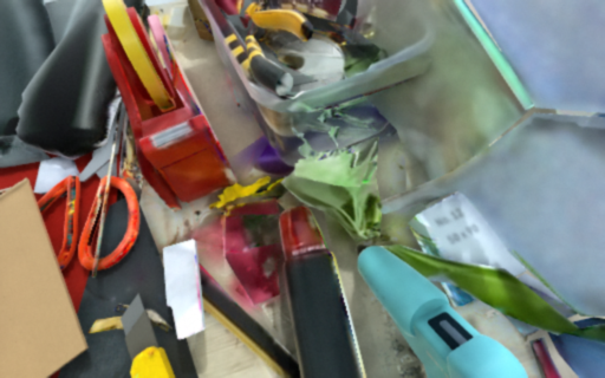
**Say whether the teal glue gun at pixel (415, 306) is located less than 9.4 cm from the camera that shot this.**
no

**Say whether pixel (346, 208) is located less than 11 cm from the camera that shot this.**
no

**Say whether the long green strip at pixel (516, 306) is located less than 50 cm from the camera that shot this.**
yes

**Say whether the red tape dispenser at pixel (162, 109) is located less than 20 cm from the camera that shot this.**
no

**Say whether the long black cylinder at pixel (321, 288) is located less than 10 cm from the camera that shot this.**
no

**Say whether pixel (299, 73) is located less than 47 cm from the camera that shot this.**
yes

**Quick one: pixel (446, 334) nearer the lens than pixel (268, 242)?**
yes

